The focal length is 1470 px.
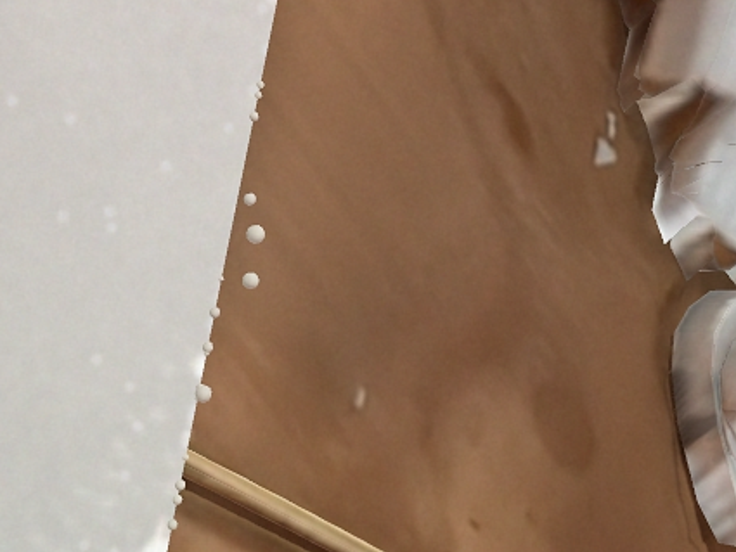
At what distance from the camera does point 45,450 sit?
9.94 inches

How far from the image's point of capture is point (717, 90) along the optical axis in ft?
1.17

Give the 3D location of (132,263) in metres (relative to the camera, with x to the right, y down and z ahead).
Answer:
(-0.042, -0.002, 0.262)

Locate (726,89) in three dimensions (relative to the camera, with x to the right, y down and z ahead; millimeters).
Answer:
(87, -45, 357)

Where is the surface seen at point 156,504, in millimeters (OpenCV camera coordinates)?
(-38, 41, 264)

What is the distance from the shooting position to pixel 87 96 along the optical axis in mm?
258

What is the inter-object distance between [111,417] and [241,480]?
0.163ft

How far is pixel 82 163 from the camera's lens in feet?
0.84

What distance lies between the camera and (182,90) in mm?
269

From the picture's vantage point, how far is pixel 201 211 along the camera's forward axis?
0.888 ft

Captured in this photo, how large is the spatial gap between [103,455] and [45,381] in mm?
17

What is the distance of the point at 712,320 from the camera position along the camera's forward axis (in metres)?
0.37

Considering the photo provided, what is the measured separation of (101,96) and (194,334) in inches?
1.84

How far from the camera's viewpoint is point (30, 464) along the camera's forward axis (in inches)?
9.87

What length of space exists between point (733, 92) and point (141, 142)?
6.37 inches

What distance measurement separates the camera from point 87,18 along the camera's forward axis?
0.847 ft
